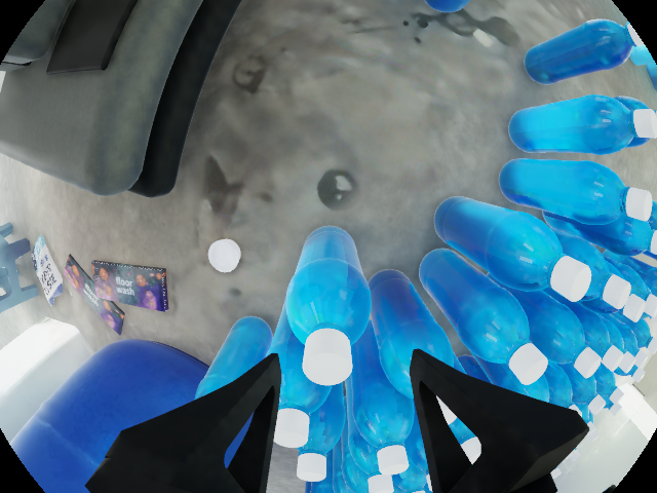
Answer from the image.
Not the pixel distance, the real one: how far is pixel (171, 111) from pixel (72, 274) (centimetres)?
Estimated: 54.5 centimetres.

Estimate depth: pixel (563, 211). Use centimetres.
Approximately 22.4 centimetres.

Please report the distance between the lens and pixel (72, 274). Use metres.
Its depth is about 0.422 metres.

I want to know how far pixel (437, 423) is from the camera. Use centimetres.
It's about 7.6 centimetres away.

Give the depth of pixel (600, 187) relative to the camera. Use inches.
About 6.2 inches.

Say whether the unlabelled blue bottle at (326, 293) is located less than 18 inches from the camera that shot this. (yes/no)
Yes

